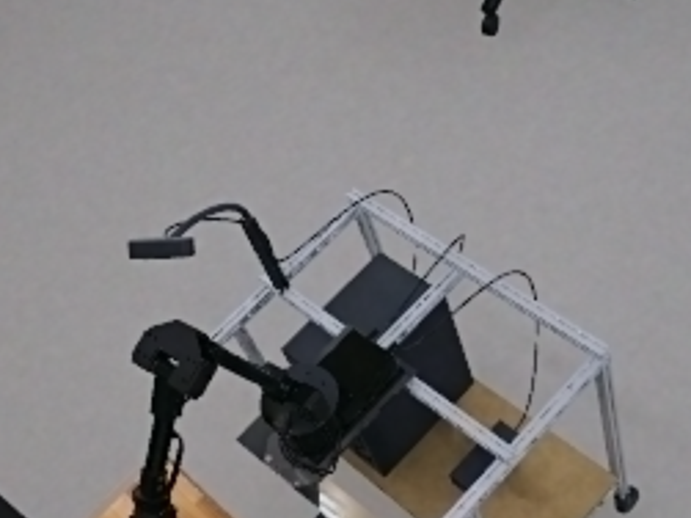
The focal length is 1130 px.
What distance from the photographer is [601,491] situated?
1942 millimetres

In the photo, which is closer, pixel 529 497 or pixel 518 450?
pixel 518 450

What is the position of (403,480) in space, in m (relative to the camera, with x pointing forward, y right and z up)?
(2.049, 0.105, -0.401)

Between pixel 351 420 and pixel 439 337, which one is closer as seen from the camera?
pixel 351 420

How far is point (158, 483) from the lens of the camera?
140.2 cm

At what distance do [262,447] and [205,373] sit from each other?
39.1cm

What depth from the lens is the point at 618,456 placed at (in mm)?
1896

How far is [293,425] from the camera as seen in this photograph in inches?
61.92

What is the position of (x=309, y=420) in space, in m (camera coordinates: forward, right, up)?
(1.560, -0.049, -0.222)

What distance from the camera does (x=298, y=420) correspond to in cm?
157.6

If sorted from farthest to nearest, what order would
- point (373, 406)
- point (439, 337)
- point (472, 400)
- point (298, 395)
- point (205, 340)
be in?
point (472, 400), point (439, 337), point (373, 406), point (298, 395), point (205, 340)

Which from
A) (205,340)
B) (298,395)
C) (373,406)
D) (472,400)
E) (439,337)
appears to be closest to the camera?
(205,340)

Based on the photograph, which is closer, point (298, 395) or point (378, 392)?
point (298, 395)

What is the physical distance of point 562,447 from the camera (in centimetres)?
200.8

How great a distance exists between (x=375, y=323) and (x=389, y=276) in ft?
0.315

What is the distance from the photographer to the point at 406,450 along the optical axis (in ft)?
6.763

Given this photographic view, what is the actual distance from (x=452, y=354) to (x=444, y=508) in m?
0.271

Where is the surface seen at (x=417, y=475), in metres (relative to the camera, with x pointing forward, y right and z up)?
(2.048, 0.129, -0.391)

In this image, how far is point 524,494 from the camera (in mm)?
1975

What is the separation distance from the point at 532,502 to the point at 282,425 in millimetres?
594

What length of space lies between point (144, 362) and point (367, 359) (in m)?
0.407

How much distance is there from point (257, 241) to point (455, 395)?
0.561 m

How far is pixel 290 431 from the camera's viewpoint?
1569 millimetres
